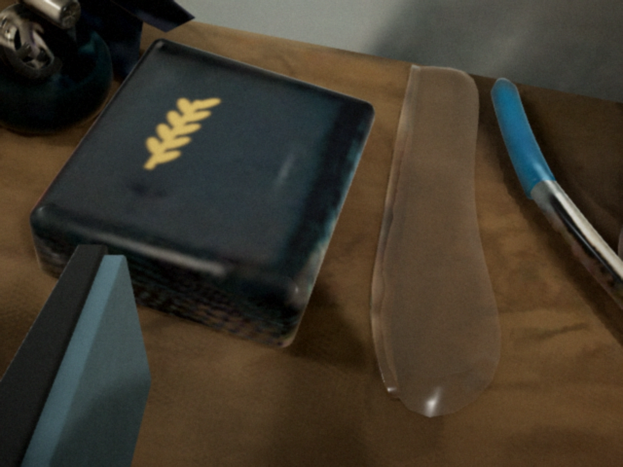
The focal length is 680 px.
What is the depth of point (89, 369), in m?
0.085
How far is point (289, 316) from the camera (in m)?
0.186
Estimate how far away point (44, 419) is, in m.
0.076
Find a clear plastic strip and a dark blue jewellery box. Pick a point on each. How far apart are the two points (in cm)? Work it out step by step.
Clear plastic strip: pixel (444, 352), depth ≈ 20.8 cm
Dark blue jewellery box: pixel (238, 228), depth ≈ 18.7 cm
Gap in the image plane ≈ 7.2 cm
Depth gap = 20.8 - 18.7 = 2.1 cm
Distance = √(gap in the image plane² + depth gap²) = √(7.2² + 2.1²) = 7.5 cm
